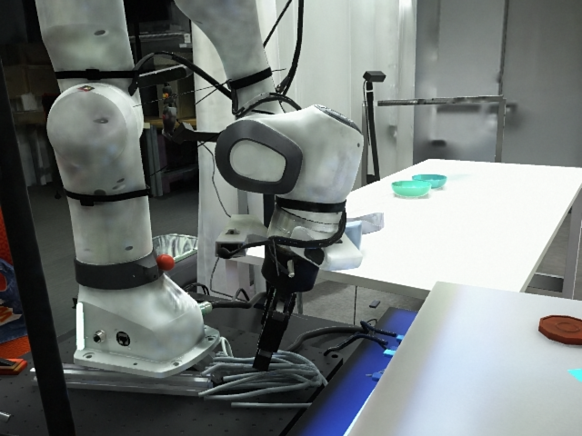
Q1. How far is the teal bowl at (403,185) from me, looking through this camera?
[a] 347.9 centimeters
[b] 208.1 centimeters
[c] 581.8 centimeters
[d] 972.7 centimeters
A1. [b] 208.1 centimeters

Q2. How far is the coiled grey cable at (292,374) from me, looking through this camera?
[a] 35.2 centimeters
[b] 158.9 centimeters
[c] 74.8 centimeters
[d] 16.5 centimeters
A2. [c] 74.8 centimeters

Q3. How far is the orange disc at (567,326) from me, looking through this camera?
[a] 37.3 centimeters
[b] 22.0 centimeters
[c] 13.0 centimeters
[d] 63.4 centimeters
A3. [d] 63.4 centimeters

